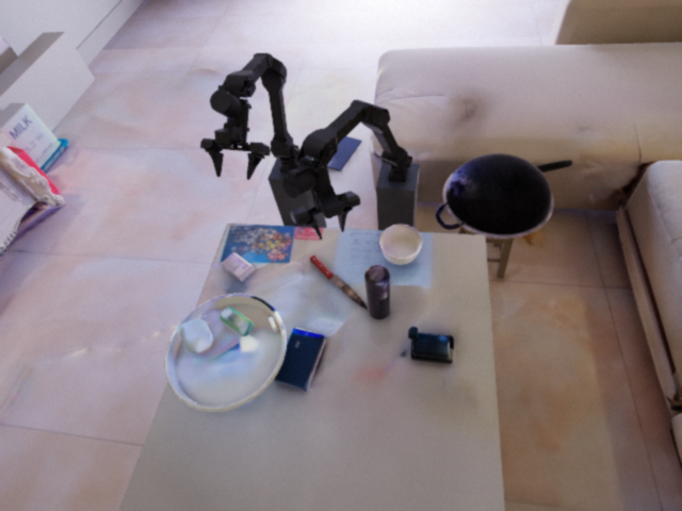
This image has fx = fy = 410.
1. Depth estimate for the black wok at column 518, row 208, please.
1.33 m
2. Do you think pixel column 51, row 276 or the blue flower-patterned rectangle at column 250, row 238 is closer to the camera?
the blue flower-patterned rectangle at column 250, row 238
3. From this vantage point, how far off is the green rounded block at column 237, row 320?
1.08 m
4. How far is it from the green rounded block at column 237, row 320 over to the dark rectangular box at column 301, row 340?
0.18 m
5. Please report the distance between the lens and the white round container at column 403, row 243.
1.28 m
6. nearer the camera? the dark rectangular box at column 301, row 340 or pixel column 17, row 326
the dark rectangular box at column 301, row 340
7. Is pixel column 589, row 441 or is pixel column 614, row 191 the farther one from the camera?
pixel column 614, row 191
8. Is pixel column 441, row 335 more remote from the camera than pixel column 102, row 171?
no
